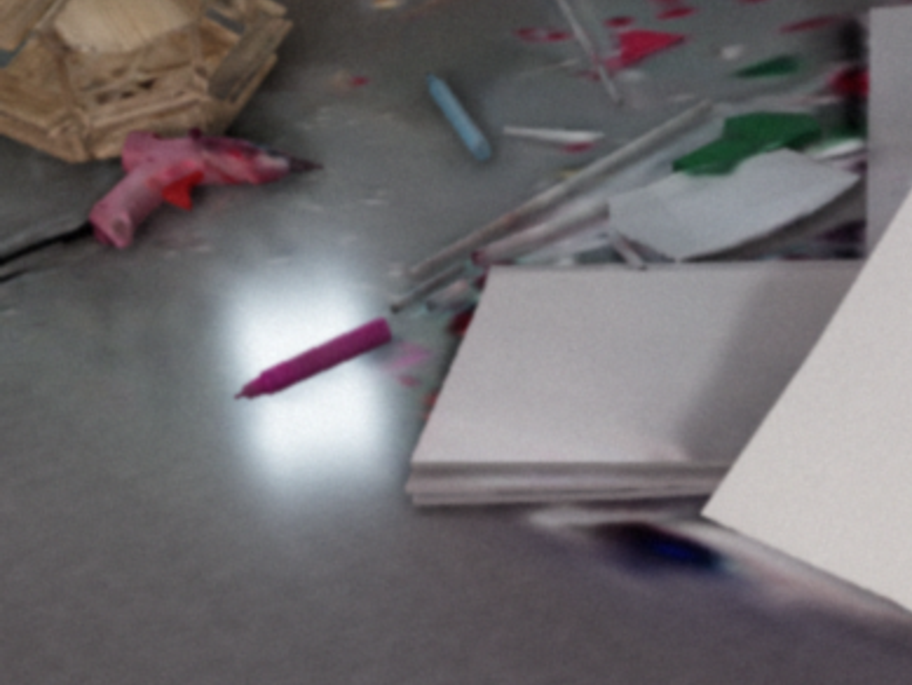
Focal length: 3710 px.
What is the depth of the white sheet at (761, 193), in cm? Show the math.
True size ≈ 15.4 cm
Endpoints: (620, 234), (843, 170)
Size in the image = √((843 − 620)² + (234 − 170)²) = 232 px
Distance = focal length × true size ÷ size in the image = 3710 × 15.4 ÷ 232 = 246.3 cm
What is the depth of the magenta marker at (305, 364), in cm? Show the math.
True size ≈ 10.5 cm
Endpoints: (234, 397), (389, 327)
Size in the image = √((389 − 234)² + (397 − 327)²) = 170 px
Distance = focal length × true size ÷ size in the image = 3710 × 10.5 ÷ 170 = 229.1 cm
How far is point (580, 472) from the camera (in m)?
2.131
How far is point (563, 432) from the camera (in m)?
2.149
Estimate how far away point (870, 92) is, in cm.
244.6
